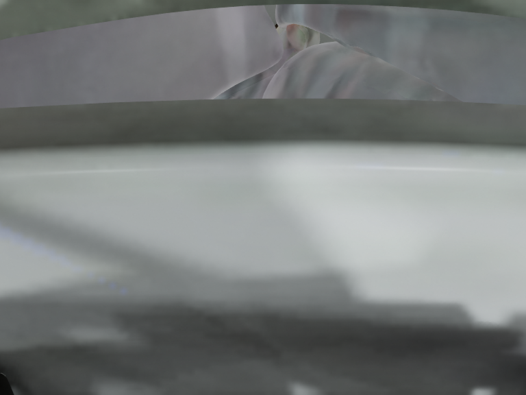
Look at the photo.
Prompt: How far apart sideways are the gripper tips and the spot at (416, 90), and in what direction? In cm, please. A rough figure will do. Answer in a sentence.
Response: Seen from the wrist camera, the spot at (416, 90) is offset from the fingertips by 7 cm right.

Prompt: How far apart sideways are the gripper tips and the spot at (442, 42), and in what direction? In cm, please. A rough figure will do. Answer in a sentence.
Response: Seen from the wrist camera, the spot at (442, 42) is offset from the fingertips by 7 cm right.

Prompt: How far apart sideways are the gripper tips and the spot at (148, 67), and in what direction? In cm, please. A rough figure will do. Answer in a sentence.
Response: Seen from the wrist camera, the spot at (148, 67) is offset from the fingertips by 9 cm left.

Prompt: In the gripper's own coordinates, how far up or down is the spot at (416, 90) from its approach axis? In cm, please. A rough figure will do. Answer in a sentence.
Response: The gripper's vertical error to the spot at (416, 90), expressed in its own frame, is 3 cm down.

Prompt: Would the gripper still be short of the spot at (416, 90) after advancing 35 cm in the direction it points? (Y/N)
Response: N

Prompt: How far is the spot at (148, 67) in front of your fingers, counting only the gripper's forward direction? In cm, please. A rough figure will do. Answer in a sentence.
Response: The fingertips would come level with the spot at (148, 67) after a forward move of 22 cm.

